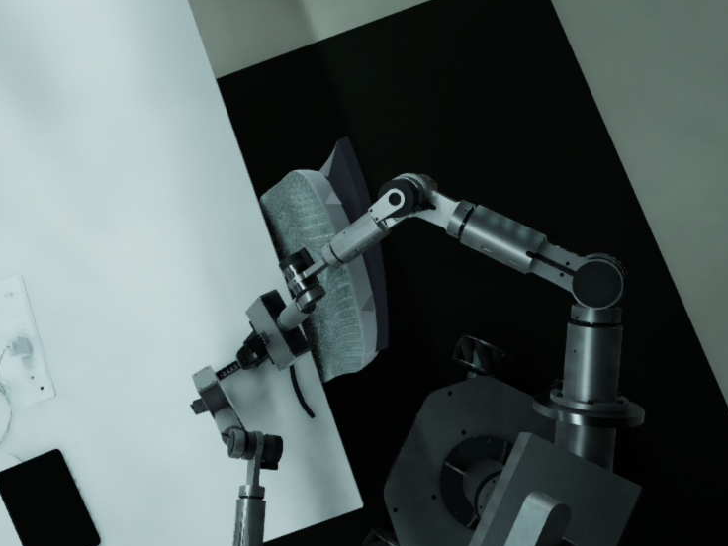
Tell me if point x=634, y=300 is beyond 3.5 m from the camera.
Answer:
no
Estimate the camera's range to the black tablet near x=59, y=533.
Answer:
1.58 m
depth from camera for point x=475, y=60
Answer:
2.55 m
Depth to point x=579, y=500, please.
Answer:
1.11 m
